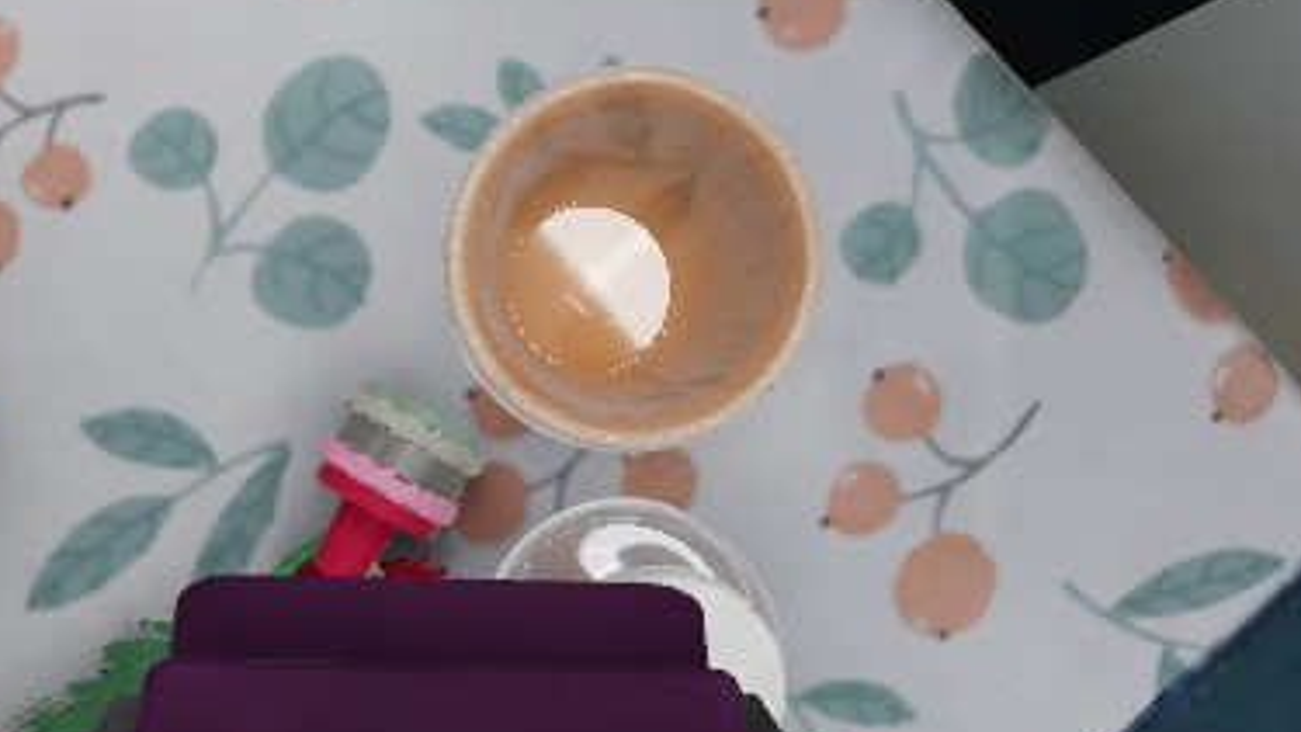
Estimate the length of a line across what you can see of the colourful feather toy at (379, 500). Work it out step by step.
Real size ≈ 3.3 cm
Opposite edges: (316, 475), (440, 525)
Apparent size = √((440 − 316)² + (525 − 475)²) = 134 px
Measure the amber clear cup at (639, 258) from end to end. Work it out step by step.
Real size ≈ 8.0 cm
Opposite edges: (440, 258), (825, 258)
Apparent size = 825 − 440 = 385 px
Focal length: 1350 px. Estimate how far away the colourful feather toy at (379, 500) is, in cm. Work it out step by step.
Distance from the camera = focal length × real size ÷ apparent size = 1350 × 3.3 ÷ 134 = 33.2 cm
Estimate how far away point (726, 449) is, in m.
0.362
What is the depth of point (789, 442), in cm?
36.2
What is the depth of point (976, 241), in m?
0.359
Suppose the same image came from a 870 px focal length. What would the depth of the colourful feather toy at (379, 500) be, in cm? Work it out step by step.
Distance from the camera = focal length × real size ÷ apparent size = 870 × 3.3 ÷ 134 = 21.4 cm
